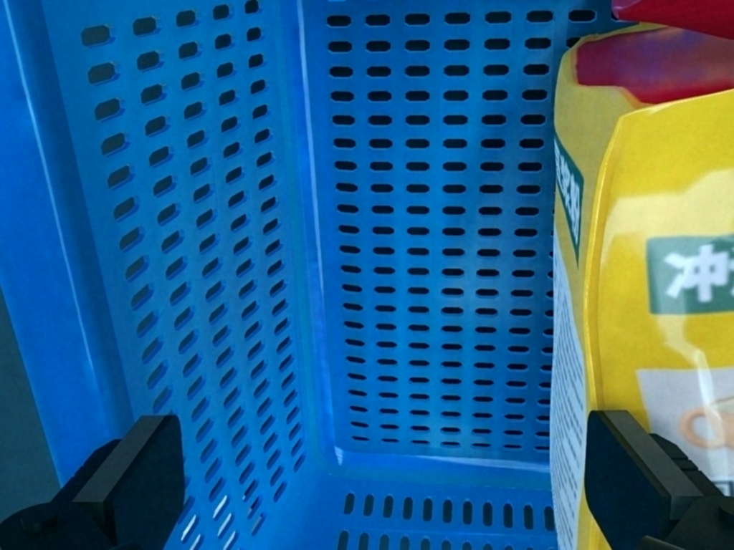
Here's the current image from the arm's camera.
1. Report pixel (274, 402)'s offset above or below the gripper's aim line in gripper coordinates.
2.6 cm down.
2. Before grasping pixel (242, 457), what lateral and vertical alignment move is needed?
4.5 cm to the left, then 3.7 cm down.
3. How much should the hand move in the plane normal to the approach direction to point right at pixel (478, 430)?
3.9 cm to the right, then 4.9 cm down.
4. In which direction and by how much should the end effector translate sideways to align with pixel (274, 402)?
3.7 cm to the left.
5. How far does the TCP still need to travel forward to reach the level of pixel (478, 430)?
About 11.4 cm.
